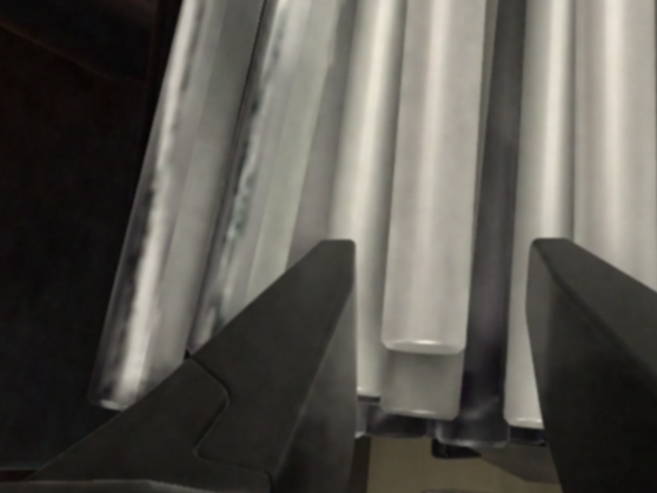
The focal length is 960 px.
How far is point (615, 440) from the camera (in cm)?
8.2
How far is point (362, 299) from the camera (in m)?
0.16
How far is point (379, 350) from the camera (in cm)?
15.6
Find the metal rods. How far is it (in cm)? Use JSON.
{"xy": [216, 64], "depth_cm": 15.5}
